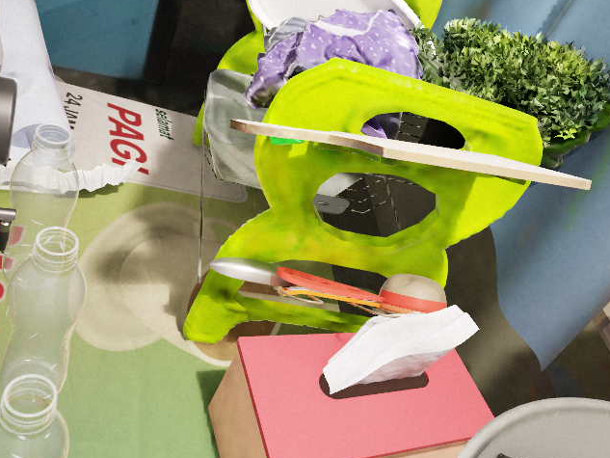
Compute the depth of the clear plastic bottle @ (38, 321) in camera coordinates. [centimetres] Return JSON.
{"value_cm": 56.5}
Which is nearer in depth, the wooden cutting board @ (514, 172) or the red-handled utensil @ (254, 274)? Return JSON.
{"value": "wooden cutting board"}
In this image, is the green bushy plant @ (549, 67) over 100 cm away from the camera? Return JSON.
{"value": false}
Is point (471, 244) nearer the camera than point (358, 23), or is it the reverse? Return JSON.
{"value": "point (358, 23)"}
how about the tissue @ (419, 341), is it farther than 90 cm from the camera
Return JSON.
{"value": false}
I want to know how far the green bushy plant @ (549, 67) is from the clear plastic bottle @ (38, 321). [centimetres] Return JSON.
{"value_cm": 54.2}
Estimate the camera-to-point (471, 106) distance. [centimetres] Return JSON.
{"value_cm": 59.0}
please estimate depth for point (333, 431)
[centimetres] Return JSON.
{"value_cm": 61.4}
